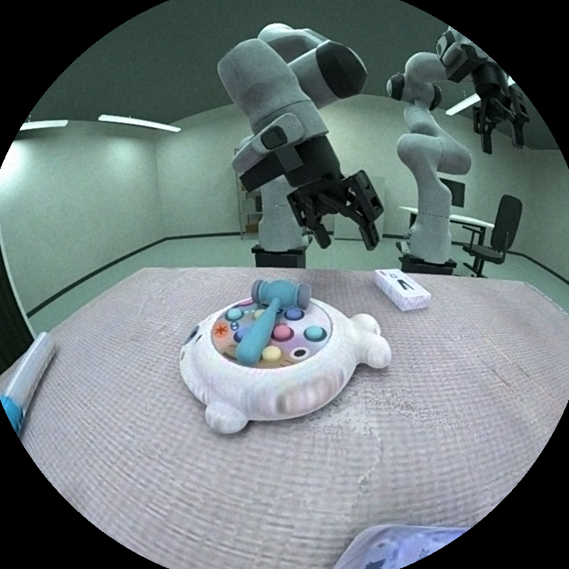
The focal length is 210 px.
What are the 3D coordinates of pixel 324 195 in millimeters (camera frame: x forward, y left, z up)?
(243, -50, 111)

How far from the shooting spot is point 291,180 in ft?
0.790

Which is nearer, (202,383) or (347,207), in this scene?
(202,383)

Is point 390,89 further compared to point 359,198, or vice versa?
point 390,89

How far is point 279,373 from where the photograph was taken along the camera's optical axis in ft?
0.559

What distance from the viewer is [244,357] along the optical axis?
0.573ft

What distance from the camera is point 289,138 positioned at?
0.614 feet

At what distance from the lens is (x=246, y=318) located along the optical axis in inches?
9.81

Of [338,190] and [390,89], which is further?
[390,89]

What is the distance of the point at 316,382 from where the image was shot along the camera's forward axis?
0.546 ft

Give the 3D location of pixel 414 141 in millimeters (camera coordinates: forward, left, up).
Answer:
(412, -359, 396)

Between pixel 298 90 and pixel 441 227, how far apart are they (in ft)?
1.771

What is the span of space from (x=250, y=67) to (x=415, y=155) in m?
0.505

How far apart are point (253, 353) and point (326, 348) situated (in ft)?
0.230

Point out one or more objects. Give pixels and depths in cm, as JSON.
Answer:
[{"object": "teal toy hammer", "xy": [253, 338], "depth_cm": 18.6}, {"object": "white stapler box", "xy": [399, 284], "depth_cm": 36.4}, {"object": "clear tube", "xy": [51, 341], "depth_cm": 20.4}]

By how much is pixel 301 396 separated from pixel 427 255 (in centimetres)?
58.1

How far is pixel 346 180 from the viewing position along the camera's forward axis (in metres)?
0.220

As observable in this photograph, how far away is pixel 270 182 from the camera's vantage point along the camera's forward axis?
575 mm
